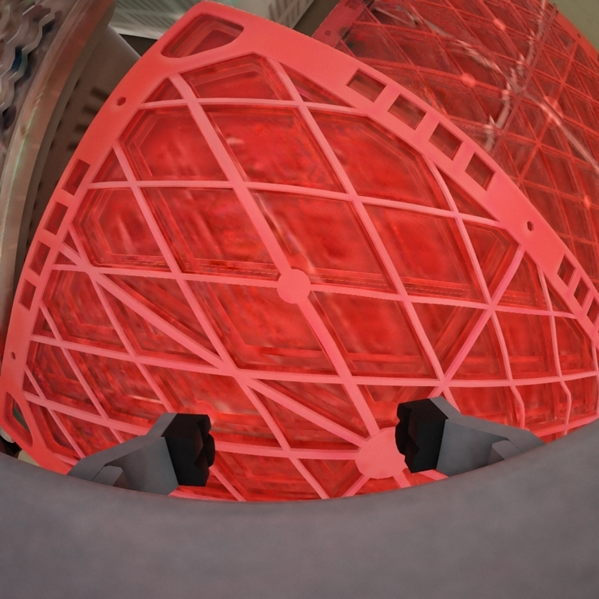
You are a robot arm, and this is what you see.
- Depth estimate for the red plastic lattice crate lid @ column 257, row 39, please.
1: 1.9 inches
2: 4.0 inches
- 2
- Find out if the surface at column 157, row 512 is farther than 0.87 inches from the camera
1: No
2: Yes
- 2
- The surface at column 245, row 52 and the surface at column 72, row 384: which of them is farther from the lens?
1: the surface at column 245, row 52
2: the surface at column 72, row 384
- 2
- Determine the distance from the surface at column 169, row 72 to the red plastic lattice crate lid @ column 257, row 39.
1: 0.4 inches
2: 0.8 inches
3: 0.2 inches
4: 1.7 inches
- 4
